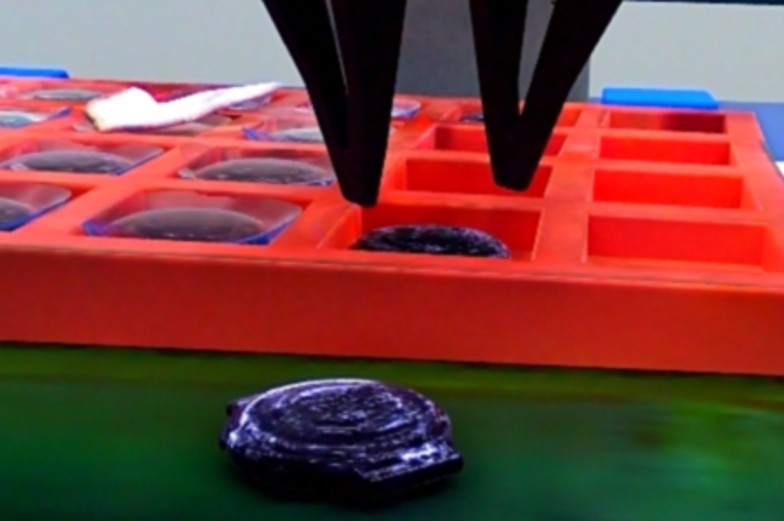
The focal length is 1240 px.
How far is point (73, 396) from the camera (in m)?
0.297
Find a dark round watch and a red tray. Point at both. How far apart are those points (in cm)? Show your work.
Dark round watch: pixel (312, 438), depth ≈ 24.7 cm
Red tray: pixel (678, 280), depth ≈ 31.8 cm
Difference across the image ≈ 9.2 cm
Depth difference = 31.8 − 24.7 = 7.1 cm
Total distance = √(difference across the image² + depth difference²) = √(9.2² + 7.1²) = 11.6 cm
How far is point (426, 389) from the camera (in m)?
0.308
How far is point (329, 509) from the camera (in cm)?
24.3
